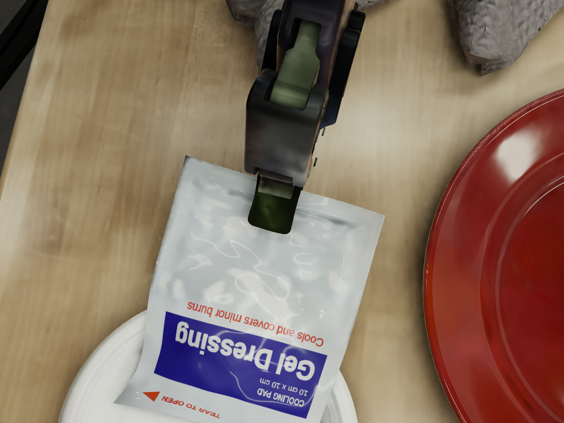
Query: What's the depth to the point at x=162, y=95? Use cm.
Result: 39.4 centimeters
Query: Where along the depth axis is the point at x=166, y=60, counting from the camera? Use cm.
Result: 39.9 centimeters
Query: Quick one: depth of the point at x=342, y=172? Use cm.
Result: 38.4 centimeters
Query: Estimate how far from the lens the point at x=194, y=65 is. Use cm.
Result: 39.8 centimeters
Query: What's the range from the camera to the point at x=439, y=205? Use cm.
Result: 35.3 centimeters
